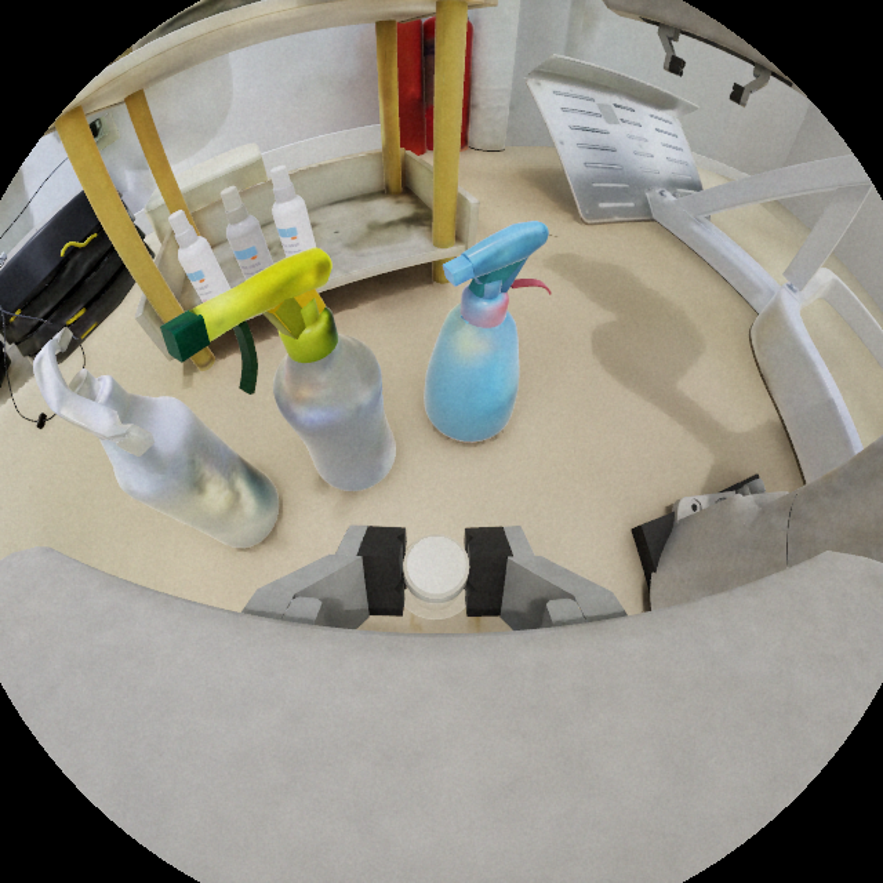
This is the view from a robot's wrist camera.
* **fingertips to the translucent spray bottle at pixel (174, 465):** 16.6 cm
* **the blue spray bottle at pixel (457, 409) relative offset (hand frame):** right: 1.6 cm / up: 0.8 cm / forward: 19.1 cm
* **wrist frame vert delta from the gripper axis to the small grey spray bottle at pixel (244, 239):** up: 18.2 cm
